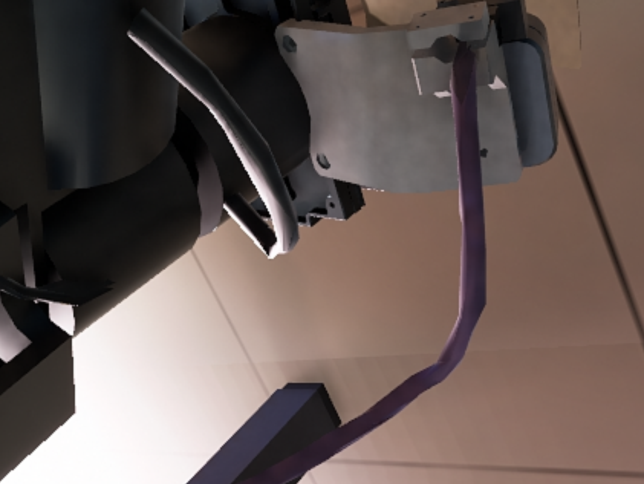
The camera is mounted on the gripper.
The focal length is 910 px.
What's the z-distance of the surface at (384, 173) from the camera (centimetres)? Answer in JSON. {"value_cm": 28.1}
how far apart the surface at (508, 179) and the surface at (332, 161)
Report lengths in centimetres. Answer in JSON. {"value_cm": 5.8}
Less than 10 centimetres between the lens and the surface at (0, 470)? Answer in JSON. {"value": false}
